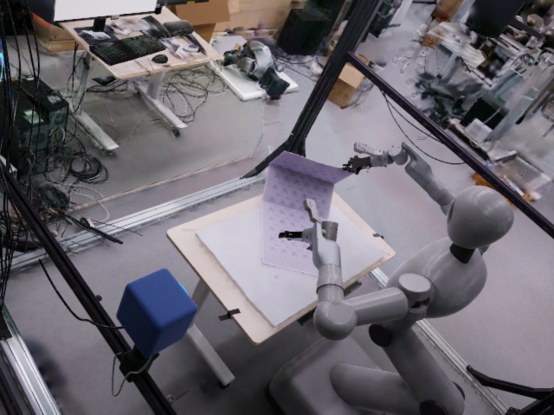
Input: depth check: the surface at 363,393 vs the surface at 452,217, which is farther
Tell me briefly.
Output: The surface at 363,393 is further.
Input: depth check: the surface at 446,397 vs the surface at 262,226, which is farther
Tell me briefly.
Output: The surface at 262,226 is further.
Input: how far is the surface at 262,226 from the surface at 3,335 in real life
Tell me briefly.
Output: I'd say 1.18 metres.
Input: Length of the straight line joining the surface at 289,411 and the surface at 363,393? Tell me briefly.
Output: I get 0.35 metres.
Input: Give me the range from the camera to the surface at 289,411. Tell me briefly.
Output: Its depth is about 2.33 metres.
Input: What is the depth value of the surface at 3,335? Tell me briefly.
Output: 2.15 metres.
